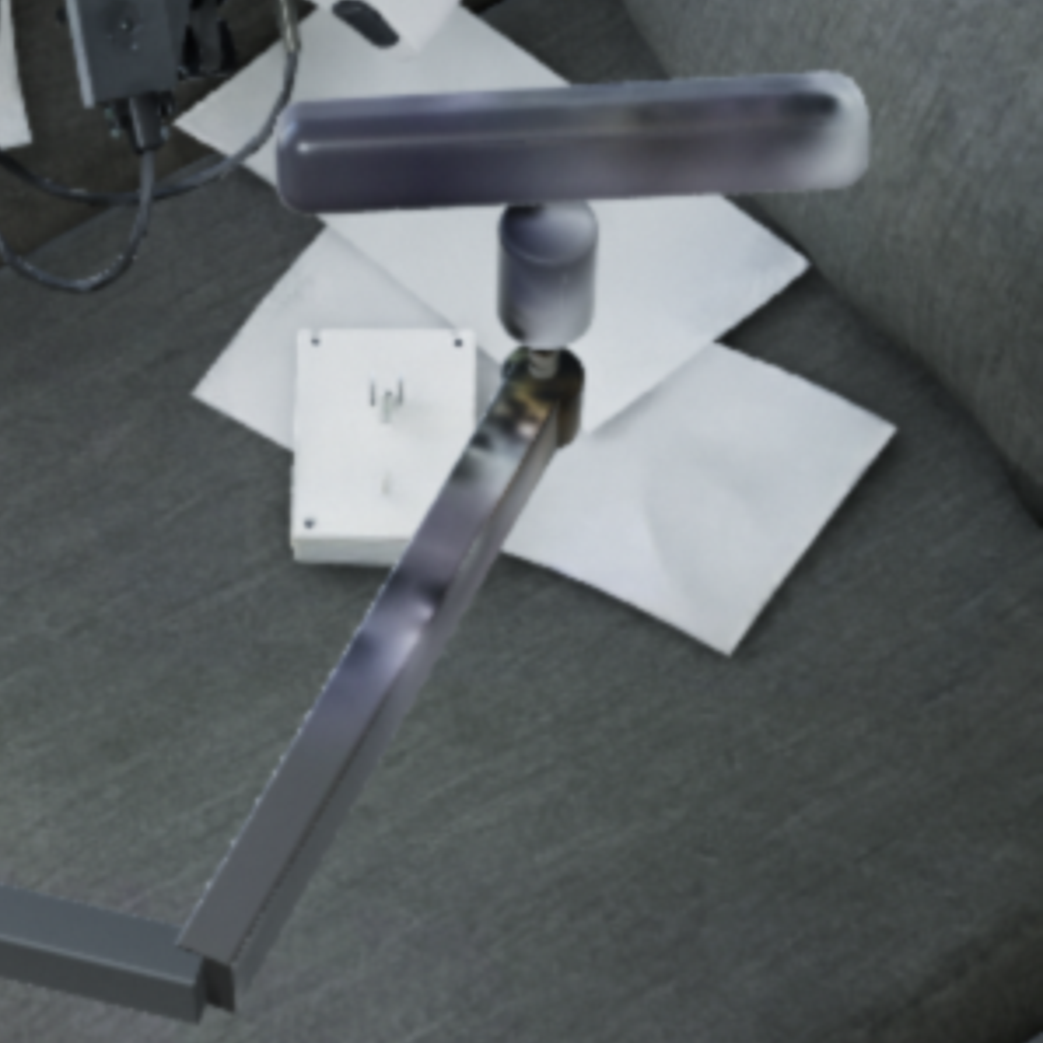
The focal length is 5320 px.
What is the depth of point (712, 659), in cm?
232.0
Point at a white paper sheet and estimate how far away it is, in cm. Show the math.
Pixel: (652, 481)
Edges: (595, 429), (806, 549)
Size in the image = sqrt((806 - 595)^2 + (549 - 429)^2) = 243 px
Real size: about 11.1 cm
Distance from the camera = focal length * real size / size in the image = 5320 * 11.1 / 243 = 243.0 cm
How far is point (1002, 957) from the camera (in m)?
2.230
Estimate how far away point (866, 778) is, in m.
2.275
